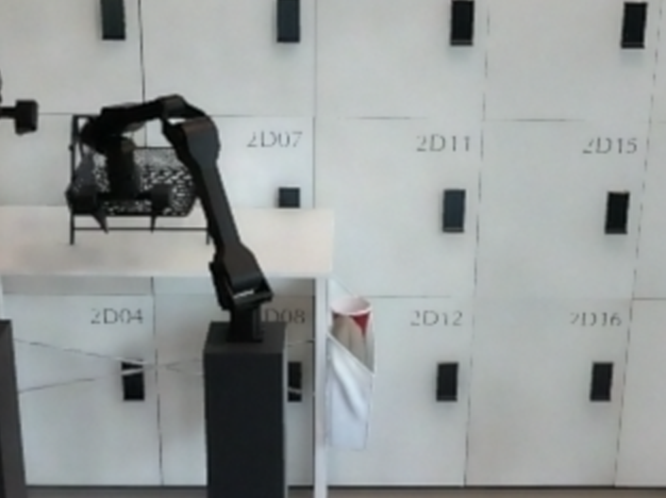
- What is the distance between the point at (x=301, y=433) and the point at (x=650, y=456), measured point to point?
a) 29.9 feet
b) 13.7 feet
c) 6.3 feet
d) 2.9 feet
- d) 2.9 feet
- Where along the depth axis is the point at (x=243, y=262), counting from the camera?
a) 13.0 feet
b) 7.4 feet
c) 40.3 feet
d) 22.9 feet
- b) 7.4 feet
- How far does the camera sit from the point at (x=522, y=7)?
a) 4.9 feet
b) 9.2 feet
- b) 9.2 feet
